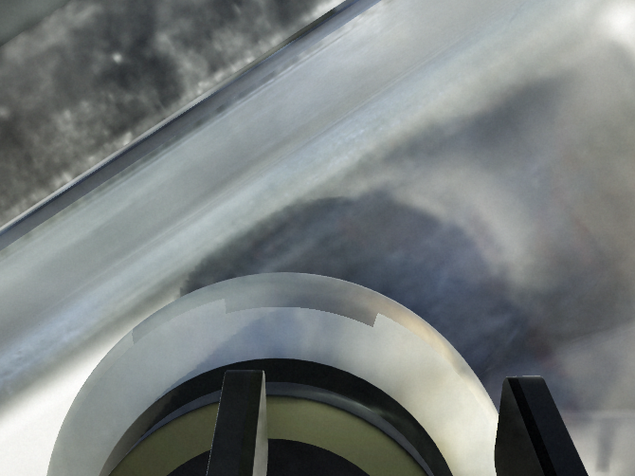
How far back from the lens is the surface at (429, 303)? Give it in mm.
345 millimetres

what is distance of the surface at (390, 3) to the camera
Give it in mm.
224 millimetres

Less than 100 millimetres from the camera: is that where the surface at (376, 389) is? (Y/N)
N

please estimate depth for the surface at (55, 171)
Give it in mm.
202 millimetres

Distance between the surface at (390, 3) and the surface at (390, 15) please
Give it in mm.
9 millimetres

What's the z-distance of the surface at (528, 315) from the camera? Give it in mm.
343 millimetres

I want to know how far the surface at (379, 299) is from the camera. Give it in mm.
253 millimetres

